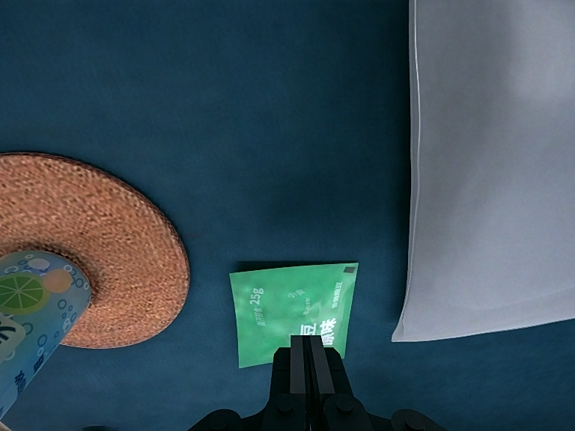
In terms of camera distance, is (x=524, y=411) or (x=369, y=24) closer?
(x=369, y=24)

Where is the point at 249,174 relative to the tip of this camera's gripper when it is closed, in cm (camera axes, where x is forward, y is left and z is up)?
(4.1, 3.0, 8.8)

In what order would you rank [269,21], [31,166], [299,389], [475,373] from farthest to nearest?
[475,373], [31,166], [269,21], [299,389]

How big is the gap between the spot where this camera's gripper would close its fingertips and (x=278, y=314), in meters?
0.08

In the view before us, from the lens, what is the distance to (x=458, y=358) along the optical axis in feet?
0.82

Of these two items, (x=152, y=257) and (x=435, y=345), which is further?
(x=435, y=345)

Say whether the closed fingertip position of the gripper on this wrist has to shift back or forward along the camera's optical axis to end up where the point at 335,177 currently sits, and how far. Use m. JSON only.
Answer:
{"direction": "forward", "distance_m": 0.044}

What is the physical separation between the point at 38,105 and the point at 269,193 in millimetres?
126

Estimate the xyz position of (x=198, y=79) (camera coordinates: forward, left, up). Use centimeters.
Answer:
(13.8, 4.4, 6.7)

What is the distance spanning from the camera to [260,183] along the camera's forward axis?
6.51 inches

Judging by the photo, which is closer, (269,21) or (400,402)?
(269,21)

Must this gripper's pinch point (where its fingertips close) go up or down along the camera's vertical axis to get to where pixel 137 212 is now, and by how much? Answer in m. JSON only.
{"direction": "up", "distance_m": 0.066}

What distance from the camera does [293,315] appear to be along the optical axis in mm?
207

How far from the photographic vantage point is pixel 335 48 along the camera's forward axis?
134 millimetres

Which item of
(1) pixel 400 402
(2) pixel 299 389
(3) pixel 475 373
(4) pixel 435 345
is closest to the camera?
(2) pixel 299 389

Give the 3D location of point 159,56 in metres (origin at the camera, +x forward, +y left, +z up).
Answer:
(0.133, 0.061, 0.075)

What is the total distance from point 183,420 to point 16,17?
1.111 feet

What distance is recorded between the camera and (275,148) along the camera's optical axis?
0.16m

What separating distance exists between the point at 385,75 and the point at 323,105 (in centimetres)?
3.4

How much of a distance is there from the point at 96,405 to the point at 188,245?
0.22 meters

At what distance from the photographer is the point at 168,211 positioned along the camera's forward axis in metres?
0.17

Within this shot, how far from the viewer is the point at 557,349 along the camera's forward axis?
24.9 centimetres

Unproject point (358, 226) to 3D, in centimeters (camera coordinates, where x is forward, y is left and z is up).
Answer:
(18.2, -4.6, -0.7)

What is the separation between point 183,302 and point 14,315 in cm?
8.7

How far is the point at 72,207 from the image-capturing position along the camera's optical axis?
0.16m

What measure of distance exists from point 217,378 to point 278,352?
175 millimetres

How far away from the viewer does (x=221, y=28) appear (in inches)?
5.06
